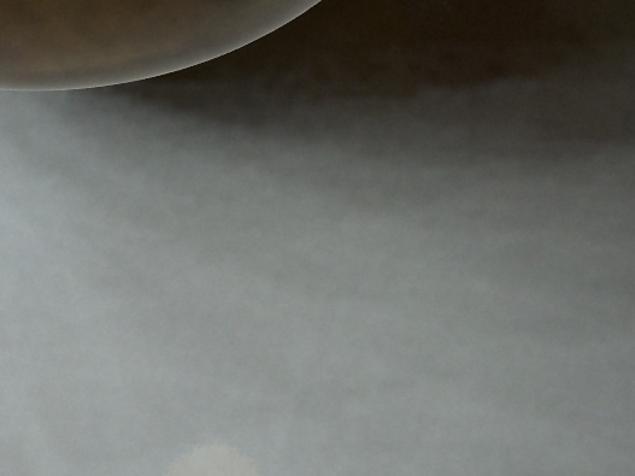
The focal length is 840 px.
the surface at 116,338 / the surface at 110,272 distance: 2.2 centimetres
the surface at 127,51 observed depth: 21.0 centimetres
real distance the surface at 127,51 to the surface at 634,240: 17.2 centimetres
